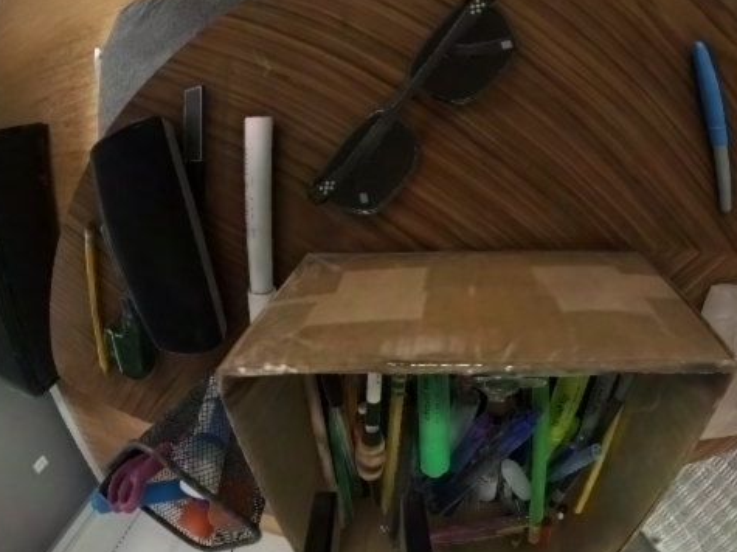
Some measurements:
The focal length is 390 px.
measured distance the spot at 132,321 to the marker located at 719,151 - 16.0 in
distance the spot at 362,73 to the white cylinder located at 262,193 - 3.2 in
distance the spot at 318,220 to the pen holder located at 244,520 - 6.9 in
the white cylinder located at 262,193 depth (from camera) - 8.1 in
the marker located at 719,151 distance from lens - 5.9 in
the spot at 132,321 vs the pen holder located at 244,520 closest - the pen holder located at 244,520
